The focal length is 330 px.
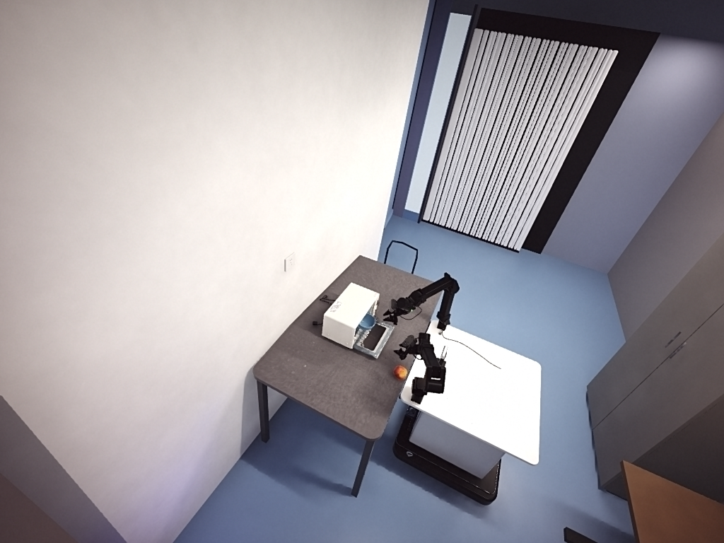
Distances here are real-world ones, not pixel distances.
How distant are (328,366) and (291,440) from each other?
786 mm

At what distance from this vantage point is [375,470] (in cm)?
218.7

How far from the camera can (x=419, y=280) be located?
2.649 m

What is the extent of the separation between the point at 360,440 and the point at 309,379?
857 mm

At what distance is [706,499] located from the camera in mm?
1596

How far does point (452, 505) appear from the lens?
208.2 centimetres

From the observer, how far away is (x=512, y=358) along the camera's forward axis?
2106mm

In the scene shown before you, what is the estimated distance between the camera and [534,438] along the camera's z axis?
170.9cm

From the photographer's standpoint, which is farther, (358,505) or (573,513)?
(573,513)

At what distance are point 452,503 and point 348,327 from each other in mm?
1327

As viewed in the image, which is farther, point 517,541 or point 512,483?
point 512,483

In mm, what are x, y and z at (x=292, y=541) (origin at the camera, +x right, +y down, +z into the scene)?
(-382, 1482, 1832)

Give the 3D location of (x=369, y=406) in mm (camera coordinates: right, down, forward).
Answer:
(38, 691, 1706)

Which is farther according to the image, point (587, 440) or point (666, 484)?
point (587, 440)

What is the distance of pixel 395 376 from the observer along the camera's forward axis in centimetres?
186.1

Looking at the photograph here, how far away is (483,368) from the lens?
201.2cm

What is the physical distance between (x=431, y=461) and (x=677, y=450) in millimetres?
1373

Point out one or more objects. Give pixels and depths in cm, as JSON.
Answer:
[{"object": "toaster oven", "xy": [347, 316], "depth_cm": 192.3}]
